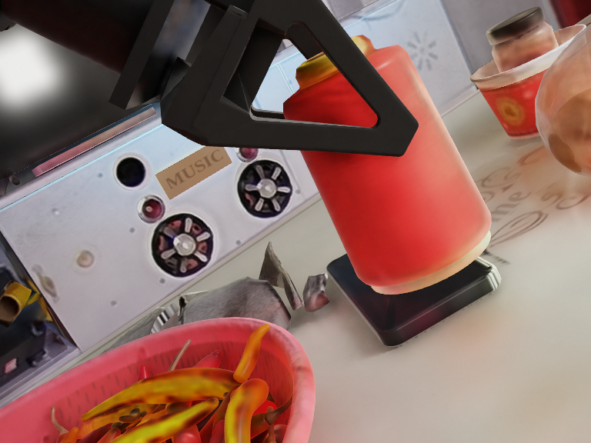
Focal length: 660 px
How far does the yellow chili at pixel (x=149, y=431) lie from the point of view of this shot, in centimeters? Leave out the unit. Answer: 32.0
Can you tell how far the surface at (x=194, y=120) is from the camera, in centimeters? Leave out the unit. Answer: 22.1
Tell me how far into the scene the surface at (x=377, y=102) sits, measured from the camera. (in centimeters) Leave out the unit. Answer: 23.8
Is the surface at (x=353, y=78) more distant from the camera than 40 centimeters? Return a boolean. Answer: false
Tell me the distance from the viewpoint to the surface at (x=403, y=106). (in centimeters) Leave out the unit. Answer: 24.1
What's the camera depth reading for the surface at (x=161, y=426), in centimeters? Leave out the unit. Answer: 32.1
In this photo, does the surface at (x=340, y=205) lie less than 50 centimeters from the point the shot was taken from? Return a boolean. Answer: true
